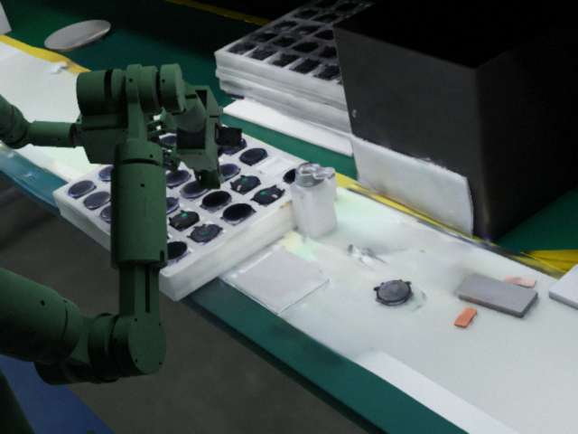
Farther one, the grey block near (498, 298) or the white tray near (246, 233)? white tray
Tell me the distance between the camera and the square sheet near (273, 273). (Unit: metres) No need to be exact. 1.4
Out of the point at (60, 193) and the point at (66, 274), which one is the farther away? point at (66, 274)
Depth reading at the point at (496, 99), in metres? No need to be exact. 1.2
